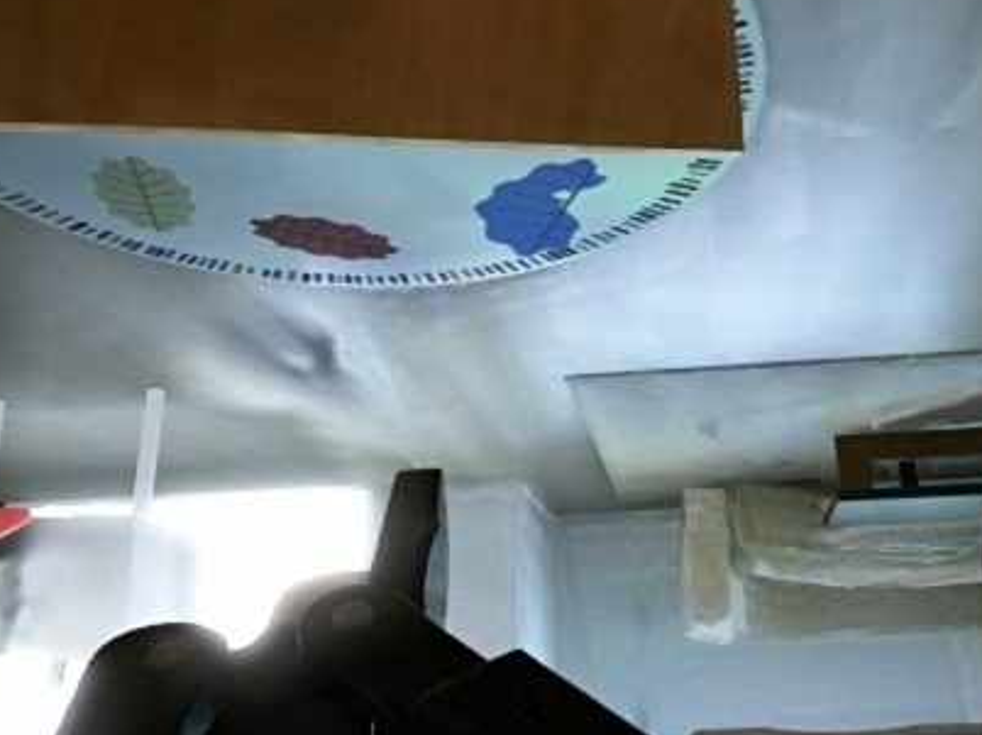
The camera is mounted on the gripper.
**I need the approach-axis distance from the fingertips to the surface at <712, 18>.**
Approx. 0.307 metres

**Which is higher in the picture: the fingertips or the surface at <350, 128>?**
The surface at <350, 128>

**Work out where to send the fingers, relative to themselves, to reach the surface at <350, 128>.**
0.096 metres to the left, 0.033 metres up, 0.264 metres forward

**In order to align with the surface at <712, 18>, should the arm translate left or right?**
Right

